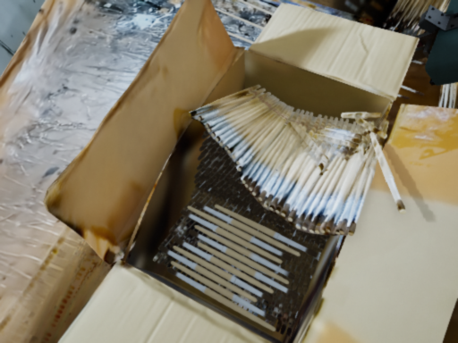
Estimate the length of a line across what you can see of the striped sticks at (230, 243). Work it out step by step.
Real size ≈ 12.9 cm
Edges: (195, 225), (294, 277)
Size in the image = √((294 − 195)² + (277 − 225)²) = 112 px
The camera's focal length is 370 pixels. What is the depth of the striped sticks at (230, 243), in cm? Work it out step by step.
Depth = focal length × real size ÷ size in the image = 370 × 12.9 ÷ 112 = 42.6 cm
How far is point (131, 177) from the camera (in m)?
0.365
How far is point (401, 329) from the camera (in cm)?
29.1
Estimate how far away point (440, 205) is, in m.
0.320
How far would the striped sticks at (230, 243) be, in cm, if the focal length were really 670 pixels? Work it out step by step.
Depth = focal length × real size ÷ size in the image = 670 × 12.9 ÷ 112 = 77.2 cm
